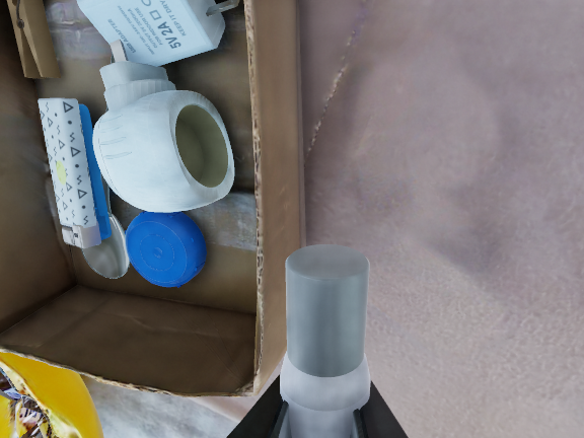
**Question:** What's the depth of the white patterned lighter at (73, 194) in this frame?
**Answer:** 209 mm

**Question:** Which is closer: the round blue container at (175, 245), the white cosmetic tube at (305, 398)?
**Answer:** The white cosmetic tube

**Question:** Camera distance of the wooden clothespin at (34, 43)?
**Answer:** 208 mm

**Question:** Is the spot at (171, 149) further back in the scene than the spot at (245, 429)? (Y/N)
**Answer:** Y

**Question:** Work out how far the spot at (122, 169) is from the camera's viewpoint.
**Answer:** 169 mm

**Question:** Say how far the white patterned lighter at (73, 194) is from the round blue container at (175, 245).
**Answer:** 60 mm

**Question:** Is the spot at (52, 243) set back farther from the camera than the spot at (122, 385)? (Y/N)
**Answer:** Y

